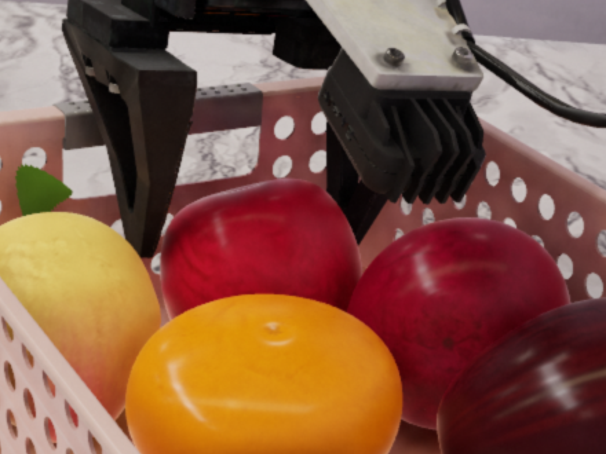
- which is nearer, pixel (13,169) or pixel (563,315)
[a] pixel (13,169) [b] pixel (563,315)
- b
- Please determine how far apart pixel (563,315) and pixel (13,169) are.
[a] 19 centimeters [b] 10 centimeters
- a
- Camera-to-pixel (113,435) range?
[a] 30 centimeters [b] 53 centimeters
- a
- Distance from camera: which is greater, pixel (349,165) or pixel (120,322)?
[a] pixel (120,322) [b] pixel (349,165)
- b
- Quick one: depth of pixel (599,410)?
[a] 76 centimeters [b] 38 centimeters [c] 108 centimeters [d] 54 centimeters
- b
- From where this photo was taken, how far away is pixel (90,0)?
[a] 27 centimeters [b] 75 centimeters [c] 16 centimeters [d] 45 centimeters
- d
